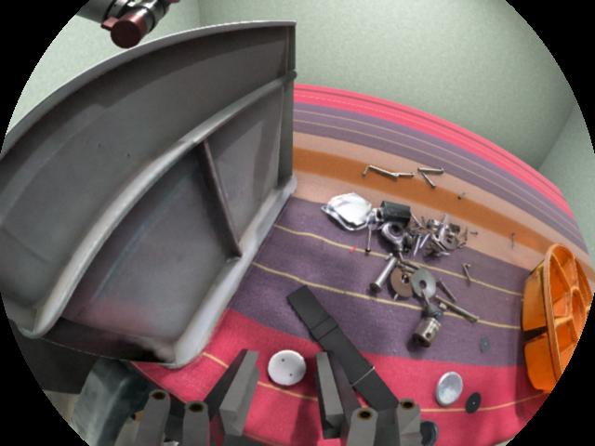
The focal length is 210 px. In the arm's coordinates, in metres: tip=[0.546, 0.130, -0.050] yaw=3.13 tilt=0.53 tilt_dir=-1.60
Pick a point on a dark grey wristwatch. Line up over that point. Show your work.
Dark grey wristwatch: pixel (355, 361)
Where the gripper would land: (287, 363)
Gap right in the picture ≈ 0.049 m
Gap up in the picture ≈ -0.001 m
Picture right, in the arm's axes = (cos(yaw), sin(yaw)) = (cos(3.13), sin(3.13)) = (-1.000, 0.012)
Picture up, in the arm's axes = (-sin(yaw), cos(yaw)) = (-0.012, -1.000)
Move = gap right * picture right + gap up * picture up = 0.049 * (-1.000, 0.012) + (-0.001) * (-0.012, -1.000) = (-0.049, 0.002) m
Goal = tip + move = (0.546, 0.130) + (-0.049, 0.002) = (0.497, 0.132) m
Length of the move = sqrt((-0.049)^2 + 0.002^2) = 0.049 m
Already lined up (within 0.02 m)? 0.049 >= 0.02, so no
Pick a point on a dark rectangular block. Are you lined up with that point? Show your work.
Dark rectangular block: pixel (392, 211)
Where the gripper would land: (287, 363)
Gap right in the picture ≈ 0.097 m
Gap up in the picture ≈ 0.125 m
Picture right, in the arm's axes = (cos(yaw), sin(yaw)) = (cos(3.13), sin(3.13)) = (-1.000, 0.012)
Picture up, in the arm's axes = (-sin(yaw), cos(yaw)) = (-0.012, -1.000)
Move = gap right * picture right + gap up * picture up = 0.097 * (-1.000, 0.012) + 0.125 * (-0.012, -1.000) = (-0.099, -0.124) m
Goal = tip + move = (0.546, 0.130) + (-0.099, -0.124) = (0.447, 0.006) m
Length of the move = sqrt((-0.099)^2 + (-0.124)^2) = 0.159 m
Lined up (within 0.02 m)? 0.159 >= 0.02, so no
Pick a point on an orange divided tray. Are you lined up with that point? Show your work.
Orange divided tray: pixel (524, 290)
Where the gripper would land: (287, 363)
Gap right in the picture ≈ 0.286 m
Gap up in the picture ≈ 0.021 m
Picture right, in the arm's axes = (cos(yaw), sin(yaw)) = (cos(3.13), sin(3.13)) = (-1.000, 0.012)
Picture up, in the arm's axes = (-sin(yaw), cos(yaw)) = (-0.012, -1.000)
Move = gap right * picture right + gap up * picture up = 0.286 * (-1.000, 0.012) + 0.021 * (-0.012, -1.000) = (-0.286, -0.018) m
Goal = tip + move = (0.546, 0.130) + (-0.286, -0.018) = (0.260, 0.112) m
Length of the move = sqrt((-0.286)^2 + (-0.018)^2) = 0.287 m
Lined up (within 0.02 m)? 0.287 >= 0.02, so no
